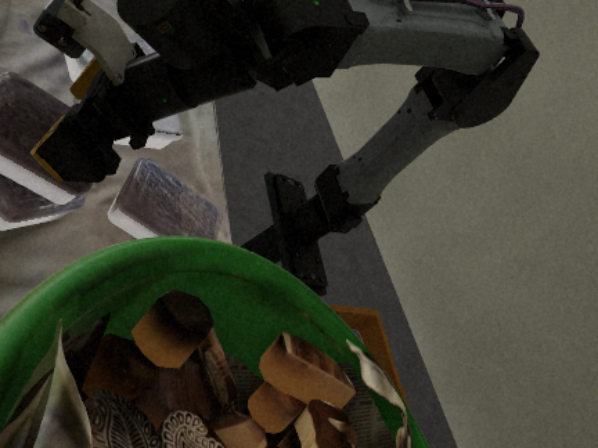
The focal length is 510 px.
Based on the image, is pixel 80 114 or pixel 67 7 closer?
pixel 67 7

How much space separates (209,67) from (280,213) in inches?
17.84

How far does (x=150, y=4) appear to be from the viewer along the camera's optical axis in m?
0.325

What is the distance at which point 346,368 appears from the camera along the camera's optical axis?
45.6 cm

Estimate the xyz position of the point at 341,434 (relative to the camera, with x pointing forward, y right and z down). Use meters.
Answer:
(0.415, 0.032, 0.160)

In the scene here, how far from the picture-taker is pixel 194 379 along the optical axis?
14.70 inches

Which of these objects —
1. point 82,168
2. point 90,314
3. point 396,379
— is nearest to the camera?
point 90,314

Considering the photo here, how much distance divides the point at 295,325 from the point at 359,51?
238 mm

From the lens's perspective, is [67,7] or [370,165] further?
[370,165]

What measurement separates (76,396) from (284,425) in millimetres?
238

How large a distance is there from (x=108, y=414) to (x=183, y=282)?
103 millimetres

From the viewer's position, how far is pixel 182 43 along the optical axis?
345mm

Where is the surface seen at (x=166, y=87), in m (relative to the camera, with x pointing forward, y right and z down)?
(0.406, -0.109, -0.113)

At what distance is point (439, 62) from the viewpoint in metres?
0.481

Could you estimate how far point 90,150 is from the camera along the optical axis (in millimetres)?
403

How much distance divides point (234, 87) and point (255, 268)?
0.484 ft

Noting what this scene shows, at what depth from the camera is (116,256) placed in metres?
0.300

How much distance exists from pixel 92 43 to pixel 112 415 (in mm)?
272

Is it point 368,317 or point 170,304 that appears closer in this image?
point 170,304

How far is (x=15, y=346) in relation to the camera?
23.0 cm

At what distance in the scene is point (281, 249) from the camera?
0.803 m

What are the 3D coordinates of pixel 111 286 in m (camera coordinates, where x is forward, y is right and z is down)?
(0.292, -0.108, 0.035)

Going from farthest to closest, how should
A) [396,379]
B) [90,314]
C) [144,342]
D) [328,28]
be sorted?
[396,379], [328,28], [144,342], [90,314]
